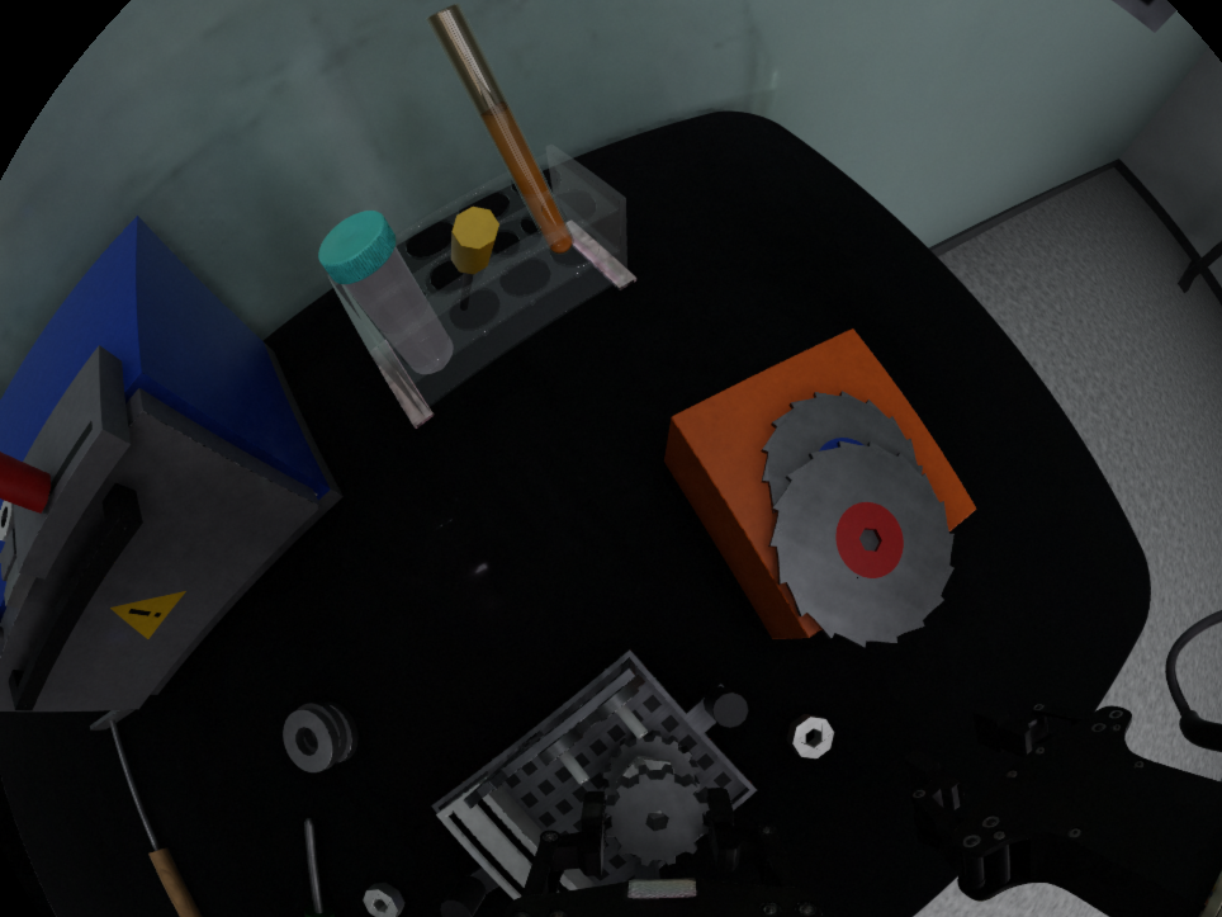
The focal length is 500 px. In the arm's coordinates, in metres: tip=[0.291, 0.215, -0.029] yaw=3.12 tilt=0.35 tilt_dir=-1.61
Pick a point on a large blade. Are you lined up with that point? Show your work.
Large blade: at (899, 502)
Where the gripper would land: (652, 785)
Gap right in the picture ≈ 0.112 m
Gap up in the picture ≈ 0.125 m
Picture right, in the arm's axes = (cos(yaw), sin(yaw)) = (cos(3.12), sin(3.12)) = (-1.000, 0.022)
Picture up, in the arm's axes = (-sin(yaw), cos(yaw)) = (-0.022, -1.000)
Move = gap right × picture right + gap up × picture up = 0.112 × (-1.000, 0.022) + 0.125 × (-0.022, -1.000) = (-0.115, -0.123) m
Goal = tip + move = (0.291, 0.215) + (-0.115, -0.123) = (0.176, 0.092) m
Length of the move = √((-0.115)² + (-0.123)²) = 0.168 m
Lined up (within 0.02 m)? 0.168 ≥ 0.02, so no
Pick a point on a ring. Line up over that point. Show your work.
Ring: at (313, 762)
Where the gripper would land: (652, 785)
Gap right in the picture ≈ -0.184 m
Gap up in the picture ≈ -0.007 m, after correcting for the viewing angle (in raw pixels, the point is above the landing spot)
Picture right, in the arm's axes = (cos(yaw), sin(yaw)) = (cos(3.12), sin(3.12)) = (-1.000, 0.022)
Picture up, in the arm's axes = (-sin(yaw), cos(yaw)) = (-0.022, -1.000)
Move = gap right × picture right + gap up × picture up = -0.184 × (-1.000, 0.022) + (-0.007) × (-0.022, -1.000) = (0.184, 0.003) m
Goal = tip + move = (0.291, 0.215) + (0.184, 0.003) = (0.475, 0.218) m
Length of the move = √(0.184² + 0.003²) = 0.184 m
Lined up before moving (within 0.02 m)? 0.184 ≥ 0.02, so no
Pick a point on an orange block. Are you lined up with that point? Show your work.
Orange block: at (733, 434)
Where the gripper would land: (652, 785)
Gap right in the picture ≈ 0.038 m
Gap up in the picture ≈ 0.159 m
Picture right, in the arm's axes = (cos(yaw), sin(yaw)) = (cos(3.12), sin(3.12)) = (-1.000, 0.022)
Picture up, in the arm's axes = (-sin(yaw), cos(yaw)) = (-0.022, -1.000)
Move = gap right × picture right + gap up × picture up = 0.038 × (-1.000, 0.022) + 0.159 × (-0.022, -1.000) = (-0.041, -0.158) m
Goal = tip + move = (0.291, 0.215) + (-0.041, -0.158) = (0.250, 0.057) m
Length of the move = √((-0.041)² + (-0.158)²) = 0.163 m
Lined up (within 0.02 m)? 0.163 ≥ 0.02, so no
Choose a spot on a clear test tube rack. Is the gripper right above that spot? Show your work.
Clear test tube rack: at (562, 283)
Where the gripper would land: (652, 785)
Gap right in the picture ≈ -0.048 m
Gap up in the picture ≈ 0.263 m
Picture right, in the arm's axes = (cos(yaw), sin(yaw)) = (cos(3.12), sin(3.12)) = (-1.000, 0.022)
Picture up, in the arm's axes = (-sin(yaw), cos(yaw)) = (-0.022, -1.000)
Move = gap right × picture right + gap up × picture up = -0.048 × (-1.000, 0.022) + 0.263 × (-0.022, -1.000) = (0.042, -0.264) m
Goal = tip + move = (0.291, 0.215) + (0.042, -0.264) = (0.333, -0.049) m
Length of the move = √(0.042² + (-0.264)²) = 0.267 m
Lined up (within 0.02 m)? 0.267 ≥ 0.02, so no
